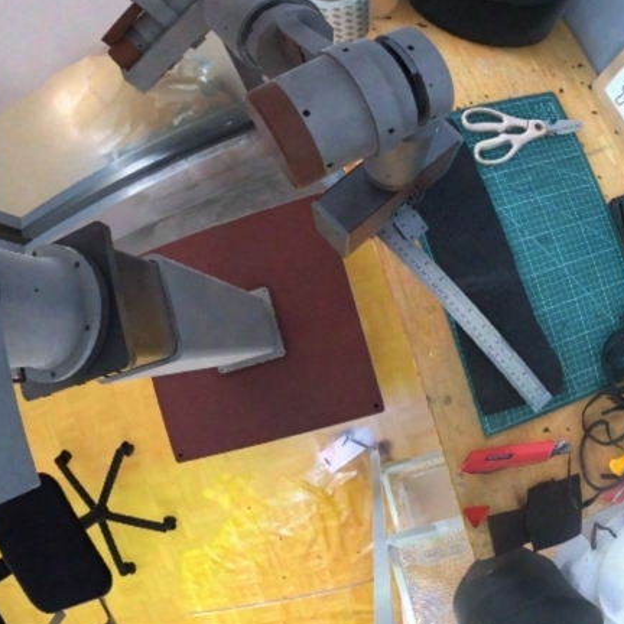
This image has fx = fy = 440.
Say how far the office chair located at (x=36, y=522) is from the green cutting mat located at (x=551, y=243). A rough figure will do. ~142 cm.
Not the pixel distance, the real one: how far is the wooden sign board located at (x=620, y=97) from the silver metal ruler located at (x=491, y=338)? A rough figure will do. ~44 cm.
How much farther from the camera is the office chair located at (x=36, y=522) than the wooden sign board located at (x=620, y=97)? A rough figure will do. ~51 cm.
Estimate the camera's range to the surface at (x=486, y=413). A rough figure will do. ~54 cm.
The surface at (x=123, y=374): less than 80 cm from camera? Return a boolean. True
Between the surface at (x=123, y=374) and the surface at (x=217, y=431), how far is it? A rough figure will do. ~60 cm.
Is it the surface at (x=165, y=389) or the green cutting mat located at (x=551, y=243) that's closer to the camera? The green cutting mat located at (x=551, y=243).
